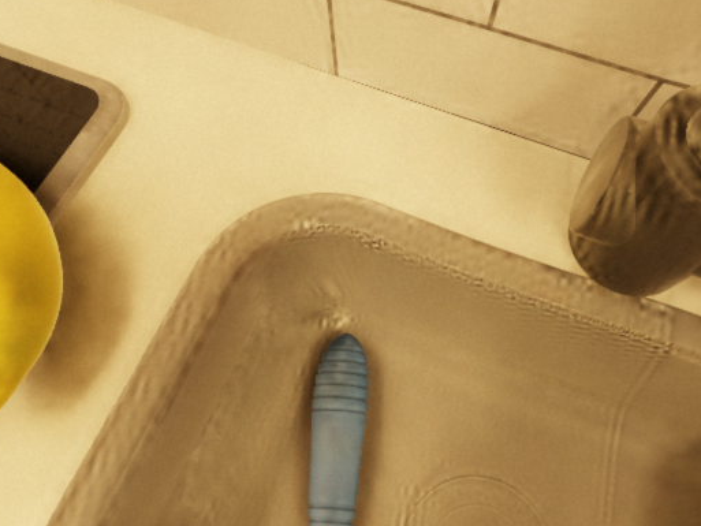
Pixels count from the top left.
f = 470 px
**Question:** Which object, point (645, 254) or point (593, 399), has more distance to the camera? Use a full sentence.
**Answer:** Of the pair point (645, 254) and point (593, 399), the one farther out is point (593, 399).

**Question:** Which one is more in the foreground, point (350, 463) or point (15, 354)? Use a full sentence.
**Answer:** Out of point (350, 463) and point (15, 354), closest to the camera is point (15, 354).

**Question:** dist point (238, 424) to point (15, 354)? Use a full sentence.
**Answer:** Going straight from point (238, 424) to point (15, 354) covers 0.095 m.

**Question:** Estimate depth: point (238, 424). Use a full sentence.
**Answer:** Point (238, 424) lies at roughly 0.194 m from the camera.

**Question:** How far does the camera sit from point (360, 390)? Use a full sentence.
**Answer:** Point (360, 390) lies at roughly 0.187 m from the camera.

